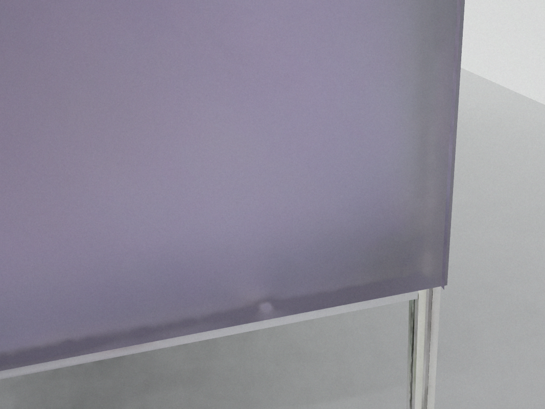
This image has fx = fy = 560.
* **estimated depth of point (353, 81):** 55.6 centimetres
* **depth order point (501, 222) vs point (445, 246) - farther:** point (501, 222)
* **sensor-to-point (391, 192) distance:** 62.0 centimetres
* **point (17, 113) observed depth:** 51.2 centimetres
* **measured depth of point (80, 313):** 61.4 centimetres
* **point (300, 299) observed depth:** 66.1 centimetres
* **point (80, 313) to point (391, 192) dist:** 36.4 centimetres
